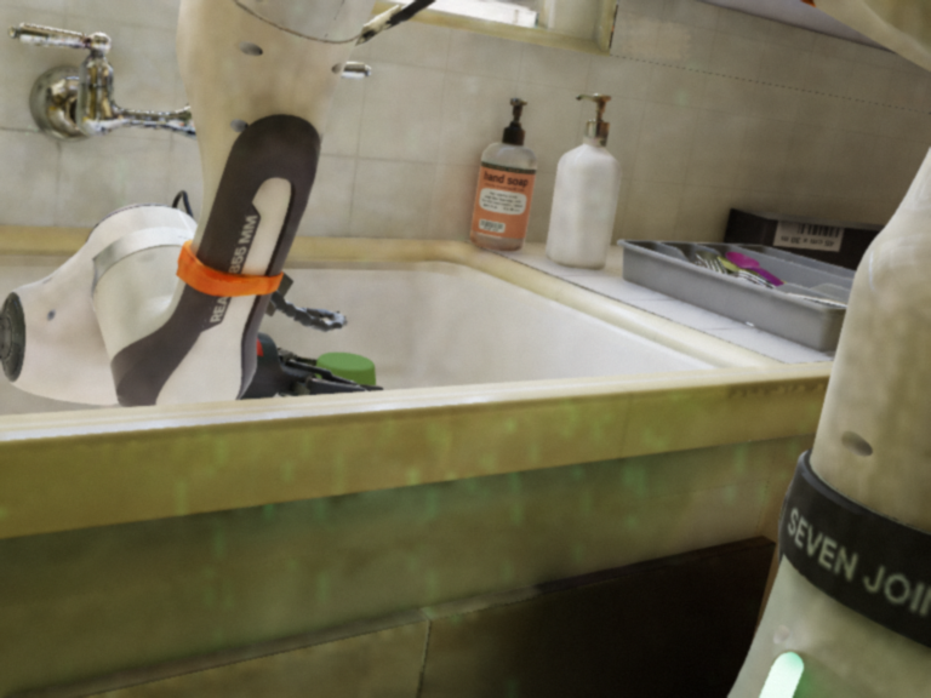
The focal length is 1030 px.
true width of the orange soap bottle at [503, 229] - 7 centimetres
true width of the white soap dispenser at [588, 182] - 8 centimetres
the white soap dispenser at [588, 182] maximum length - 14 centimetres
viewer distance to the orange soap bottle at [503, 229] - 125 centimetres
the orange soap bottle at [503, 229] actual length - 13 centimetres
